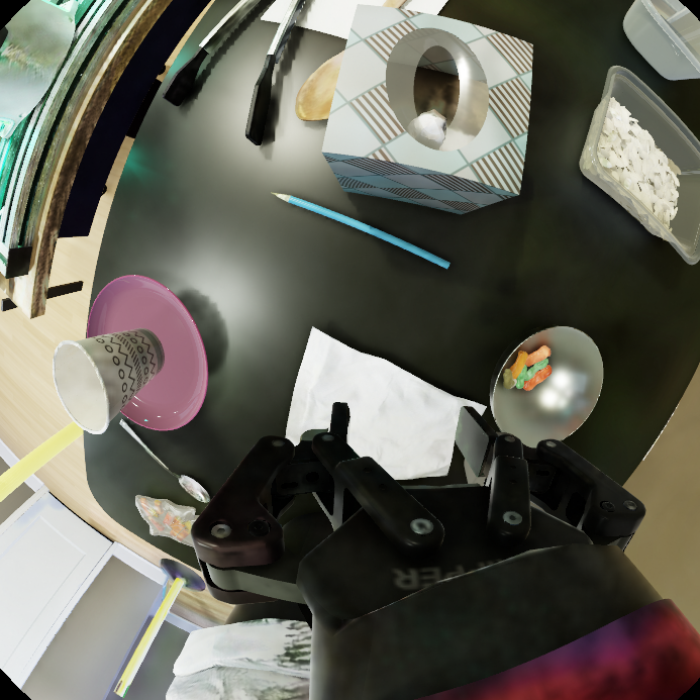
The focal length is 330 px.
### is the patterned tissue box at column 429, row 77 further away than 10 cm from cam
Yes.

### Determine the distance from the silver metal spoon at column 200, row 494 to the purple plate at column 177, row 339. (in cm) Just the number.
22.2

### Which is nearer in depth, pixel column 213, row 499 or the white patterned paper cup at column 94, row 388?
pixel column 213, row 499

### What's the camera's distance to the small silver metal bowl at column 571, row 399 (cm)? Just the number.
28.7

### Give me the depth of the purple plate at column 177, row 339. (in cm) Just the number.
33.0

